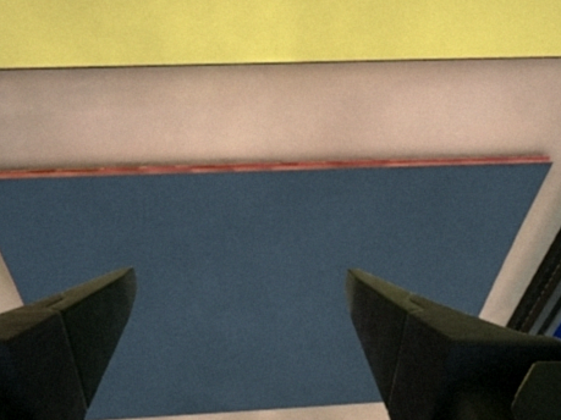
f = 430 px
Given point (117, 202) and point (103, 76), the farther one from the lens is point (117, 202).
Point (121, 418) has a depth from the camera of 33.2 centimeters.
In camera coordinates, point (374, 65) has a depth of 20.4 centimeters.
The camera is separated from point (103, 365) by 13.0 centimeters.
Point (539, 242) is at a depth of 28.2 centimeters.
Point (212, 11) is at a depth of 17.7 centimeters.
Measured point to point, point (212, 11) and point (374, 65) are 7.8 centimeters apart.
